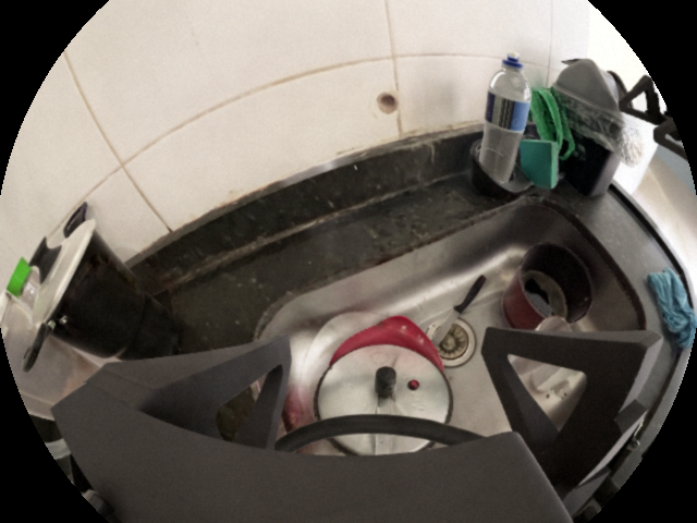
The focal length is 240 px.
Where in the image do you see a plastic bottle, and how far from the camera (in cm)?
(501, 99), 21.4 cm

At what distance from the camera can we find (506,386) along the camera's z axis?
0.248ft

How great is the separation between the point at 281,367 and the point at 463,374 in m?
0.362

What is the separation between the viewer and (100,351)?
156 millimetres

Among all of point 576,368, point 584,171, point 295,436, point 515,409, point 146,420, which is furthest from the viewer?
point 584,171

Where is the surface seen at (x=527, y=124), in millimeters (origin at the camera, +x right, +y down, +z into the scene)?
(346, -264, 330)

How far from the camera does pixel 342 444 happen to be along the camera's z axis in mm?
236

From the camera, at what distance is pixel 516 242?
416 mm

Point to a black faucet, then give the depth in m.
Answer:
(390, 422), 0.181 m

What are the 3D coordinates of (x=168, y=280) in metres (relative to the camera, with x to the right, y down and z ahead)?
(-0.296, 0.031, 0.325)

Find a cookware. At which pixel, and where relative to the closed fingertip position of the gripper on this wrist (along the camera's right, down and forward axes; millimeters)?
[73, 246], offset (-289, -51, 29)

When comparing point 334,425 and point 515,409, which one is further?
point 334,425

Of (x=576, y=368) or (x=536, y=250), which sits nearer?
(x=576, y=368)

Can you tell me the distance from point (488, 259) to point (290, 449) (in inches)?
17.80

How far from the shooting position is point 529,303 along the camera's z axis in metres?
0.285

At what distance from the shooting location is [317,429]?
0.605 ft

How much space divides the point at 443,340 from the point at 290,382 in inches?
10.53

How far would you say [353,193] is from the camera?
0.341m

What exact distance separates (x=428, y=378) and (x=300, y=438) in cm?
20.3

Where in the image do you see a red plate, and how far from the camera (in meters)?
[403,338], 0.391 meters

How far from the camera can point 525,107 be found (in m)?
0.207

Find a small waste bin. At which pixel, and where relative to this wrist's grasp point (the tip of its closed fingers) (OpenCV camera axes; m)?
[592, 140], offset (0.394, -0.242, 0.125)
